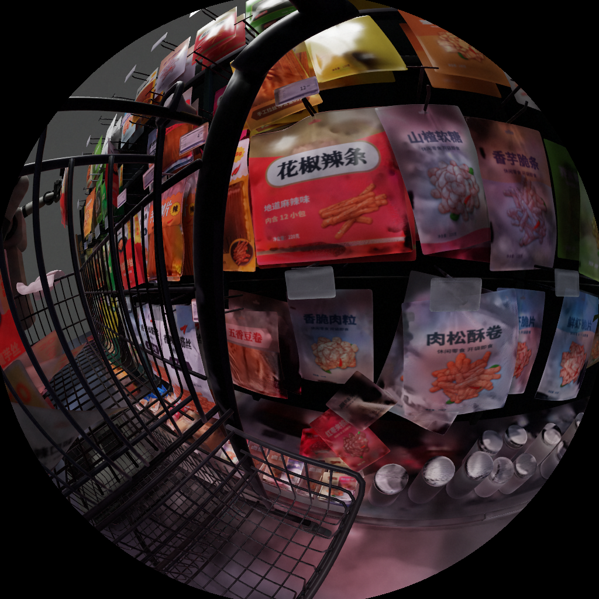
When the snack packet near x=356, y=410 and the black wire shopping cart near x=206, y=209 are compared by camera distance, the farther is the snack packet.
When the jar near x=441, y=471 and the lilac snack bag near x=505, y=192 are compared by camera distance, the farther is the jar.
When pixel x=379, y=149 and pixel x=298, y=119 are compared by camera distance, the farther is pixel x=298, y=119.
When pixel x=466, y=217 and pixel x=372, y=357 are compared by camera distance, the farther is pixel x=372, y=357.
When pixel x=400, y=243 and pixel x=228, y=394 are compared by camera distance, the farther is pixel x=400, y=243.
